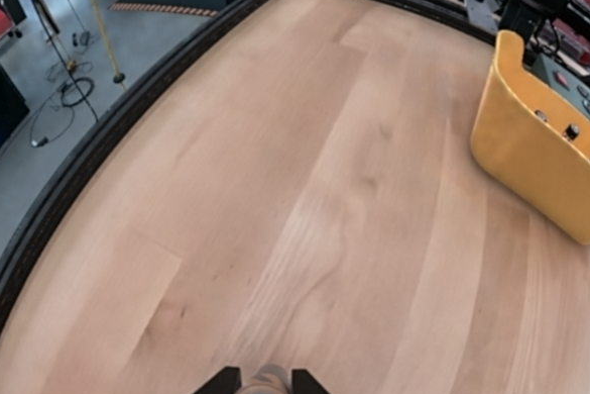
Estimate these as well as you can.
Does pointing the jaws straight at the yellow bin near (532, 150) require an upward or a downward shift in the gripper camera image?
up
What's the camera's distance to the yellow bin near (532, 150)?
approximately 14.9 cm
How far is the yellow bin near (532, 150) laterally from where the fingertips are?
17.8 cm to the right
